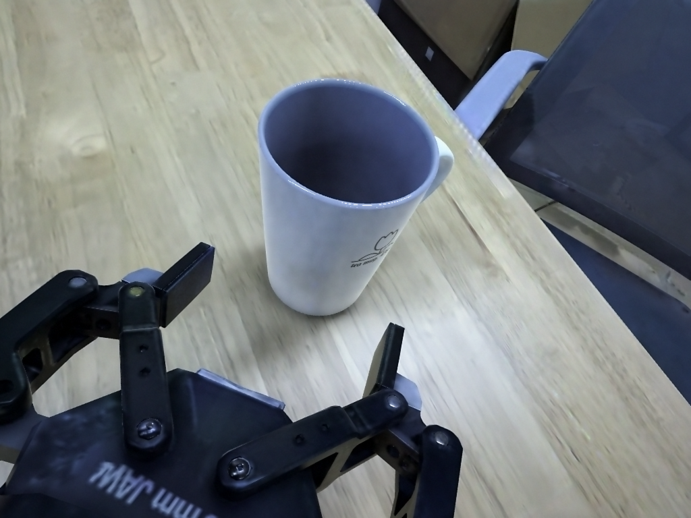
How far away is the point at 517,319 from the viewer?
306 mm

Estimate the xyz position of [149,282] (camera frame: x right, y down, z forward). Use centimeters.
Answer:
(-7.6, 0.9, 16.0)

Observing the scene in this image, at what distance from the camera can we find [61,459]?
3.97 inches

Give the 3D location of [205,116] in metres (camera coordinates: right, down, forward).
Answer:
(-0.122, -0.124, 0.357)

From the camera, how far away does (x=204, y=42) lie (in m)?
0.412

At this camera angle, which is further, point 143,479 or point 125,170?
point 125,170

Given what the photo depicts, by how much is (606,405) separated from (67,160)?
0.425 m

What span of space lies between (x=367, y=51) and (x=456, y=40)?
0.895m

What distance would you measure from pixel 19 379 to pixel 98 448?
3.0 centimetres

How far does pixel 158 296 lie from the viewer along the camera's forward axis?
15.7cm

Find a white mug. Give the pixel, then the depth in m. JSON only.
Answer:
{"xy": [312, 154], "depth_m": 0.242}

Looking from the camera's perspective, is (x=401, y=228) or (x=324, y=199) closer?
(x=324, y=199)

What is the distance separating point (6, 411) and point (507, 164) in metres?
0.688

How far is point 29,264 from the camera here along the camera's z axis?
10.20 inches

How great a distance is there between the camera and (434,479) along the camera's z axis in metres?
0.124

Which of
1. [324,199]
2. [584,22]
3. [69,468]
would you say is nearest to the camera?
[69,468]

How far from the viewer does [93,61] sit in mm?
367

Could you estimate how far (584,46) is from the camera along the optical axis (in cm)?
50.9
